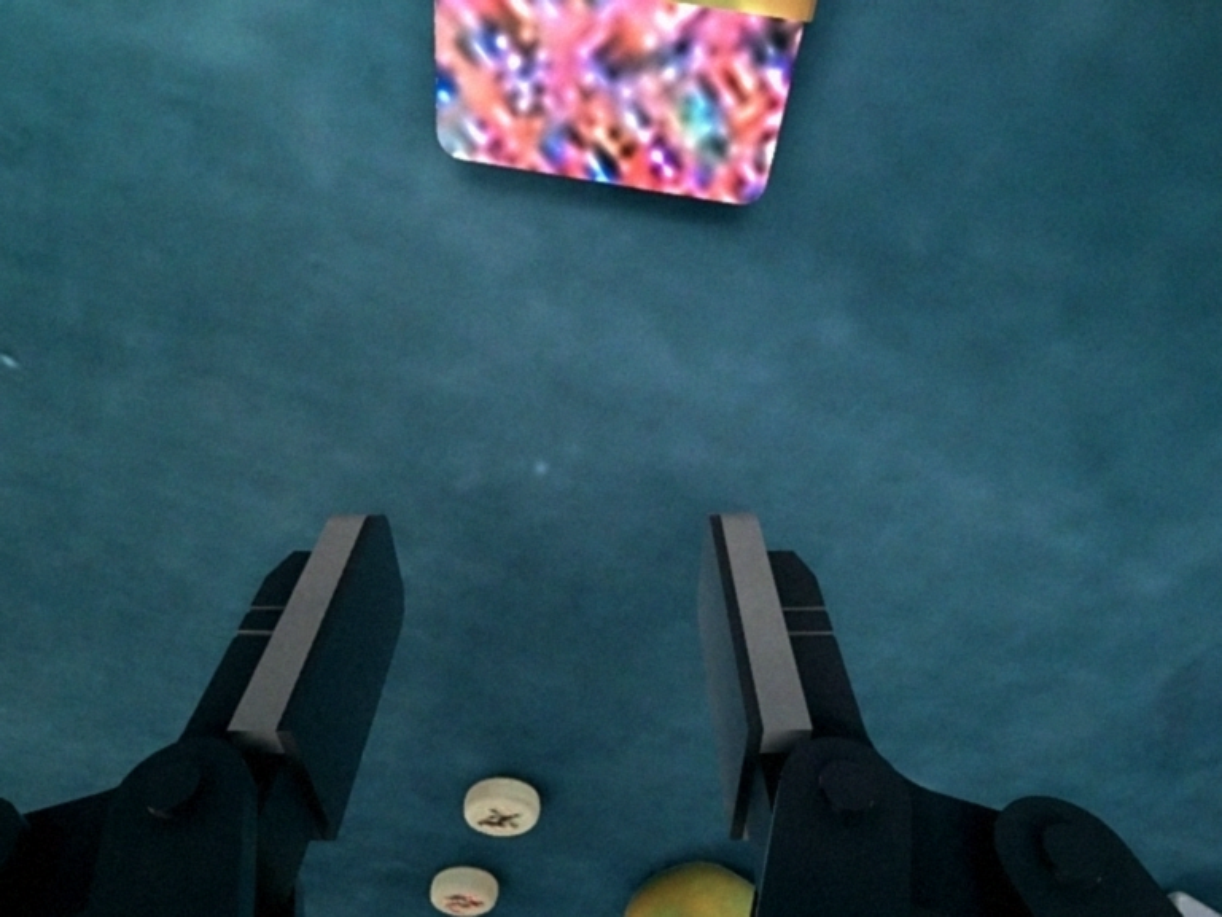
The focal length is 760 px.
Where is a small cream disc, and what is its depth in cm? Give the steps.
Location: (470, 900)
Opposite edges: (431, 890), (498, 890)
Apparent size = 498 - 431 = 67 px
Real size: about 2.6 cm
Distance = focal length * real size / apparent size = 760 * 2.6 / 67 = 29.5 cm
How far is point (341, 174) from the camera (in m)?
0.146
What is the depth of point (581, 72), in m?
0.122
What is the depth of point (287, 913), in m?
0.082
